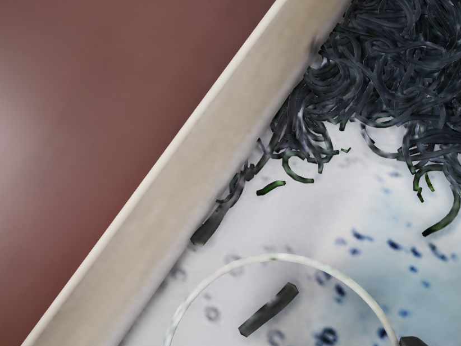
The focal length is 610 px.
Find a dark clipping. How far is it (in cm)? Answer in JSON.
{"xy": [213, 221], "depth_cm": 16.2}
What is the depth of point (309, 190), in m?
0.167
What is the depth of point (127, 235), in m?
0.117
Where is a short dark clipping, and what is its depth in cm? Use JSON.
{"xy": [285, 297], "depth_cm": 15.6}
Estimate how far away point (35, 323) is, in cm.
15.9
